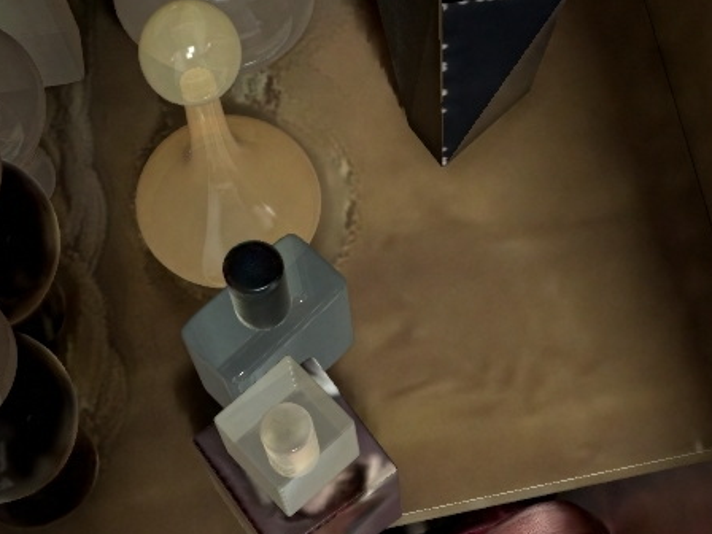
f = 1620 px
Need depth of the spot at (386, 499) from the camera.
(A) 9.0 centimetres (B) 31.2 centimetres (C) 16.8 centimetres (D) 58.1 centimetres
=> D
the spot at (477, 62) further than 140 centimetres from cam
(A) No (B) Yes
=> A
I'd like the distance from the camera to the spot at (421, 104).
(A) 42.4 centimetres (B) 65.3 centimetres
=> B
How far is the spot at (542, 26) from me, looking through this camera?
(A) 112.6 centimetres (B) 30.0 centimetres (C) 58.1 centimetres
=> C
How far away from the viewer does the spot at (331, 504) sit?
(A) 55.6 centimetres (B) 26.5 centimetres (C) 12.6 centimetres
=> A
